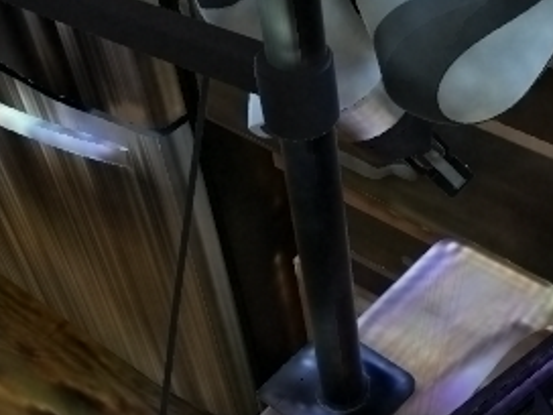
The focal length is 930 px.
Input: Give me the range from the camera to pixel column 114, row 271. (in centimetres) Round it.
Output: about 143 centimeters
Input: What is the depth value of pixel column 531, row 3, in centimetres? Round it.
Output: about 47 centimeters
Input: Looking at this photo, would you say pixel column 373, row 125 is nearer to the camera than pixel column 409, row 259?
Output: yes
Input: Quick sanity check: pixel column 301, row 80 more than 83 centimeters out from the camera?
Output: no
